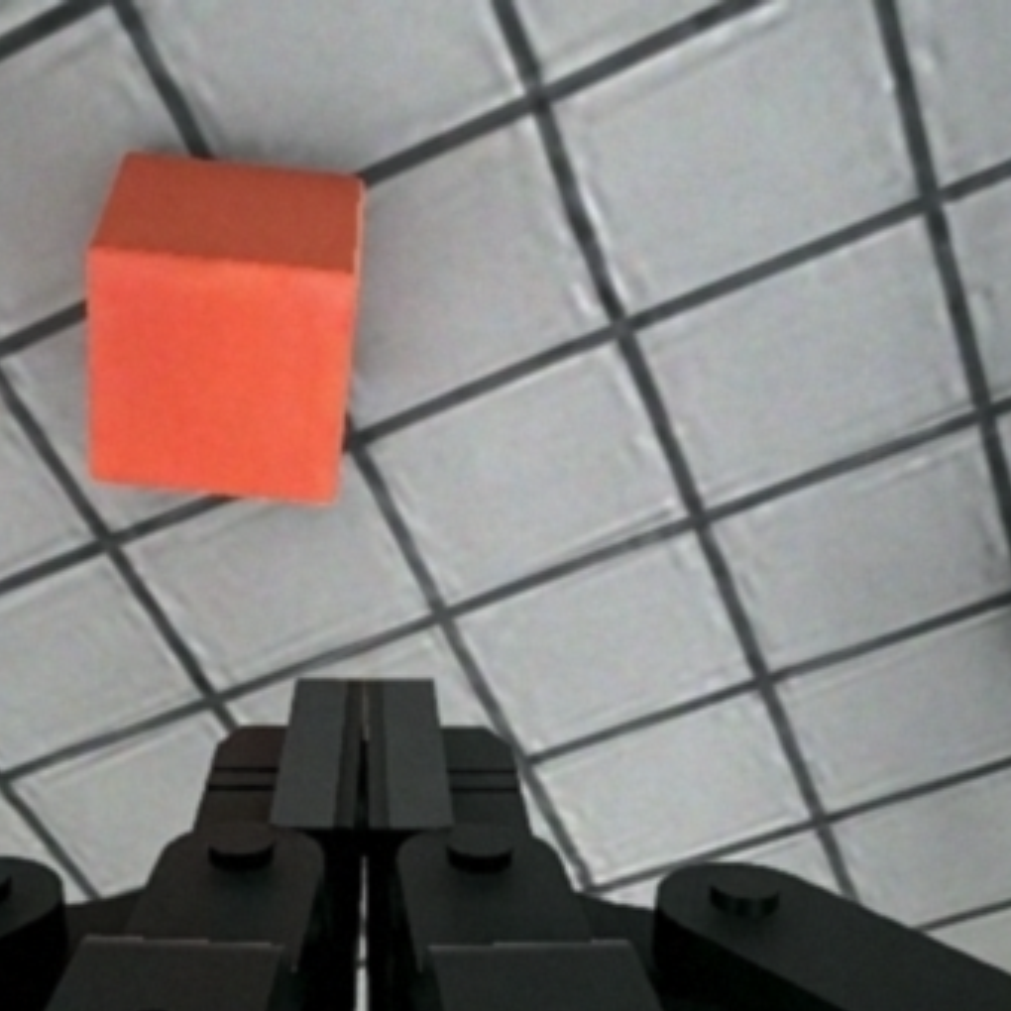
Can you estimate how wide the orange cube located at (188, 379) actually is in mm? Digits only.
35
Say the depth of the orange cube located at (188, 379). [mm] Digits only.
215
